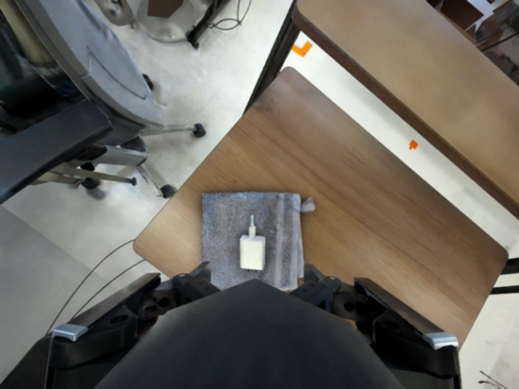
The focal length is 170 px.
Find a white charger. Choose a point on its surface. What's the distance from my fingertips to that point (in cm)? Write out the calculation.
Where the fingertips would meet: at (257, 269), depth ≈ 17.1 cm
White charger: at (250, 250), depth ≈ 26.3 cm
Forward = object depth - fingertip depth = 26.3 - 17.1 = 9.2 cm
Right of the fingertips ≈ -1.2 cm
Down from the fingertips ≈ 1.2 cm
Straight-line distance = sqrt(forward^2 + right^2 + down^2) = sqrt(9.2^2 + (-1.2)^2 + 1.2^2) = 9.4 cm
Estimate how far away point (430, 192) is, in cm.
36.3
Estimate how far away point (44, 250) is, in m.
0.89
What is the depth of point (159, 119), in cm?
57.6
